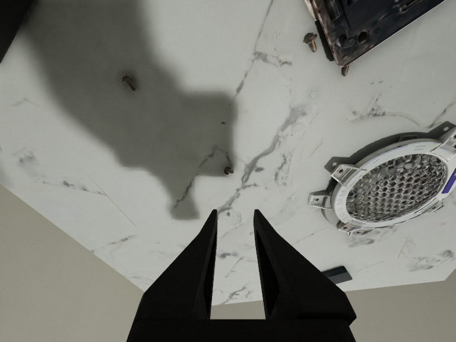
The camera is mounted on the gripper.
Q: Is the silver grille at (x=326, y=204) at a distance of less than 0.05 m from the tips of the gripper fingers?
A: no
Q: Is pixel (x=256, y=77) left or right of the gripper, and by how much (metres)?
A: 0.015 m to the right
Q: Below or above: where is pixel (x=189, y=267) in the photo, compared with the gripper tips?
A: below
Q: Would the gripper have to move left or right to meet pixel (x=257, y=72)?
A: right
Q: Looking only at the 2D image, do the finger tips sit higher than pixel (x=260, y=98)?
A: no
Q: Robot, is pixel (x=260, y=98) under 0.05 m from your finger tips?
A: no
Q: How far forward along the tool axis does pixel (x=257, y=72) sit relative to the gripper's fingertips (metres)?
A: about 0.048 m
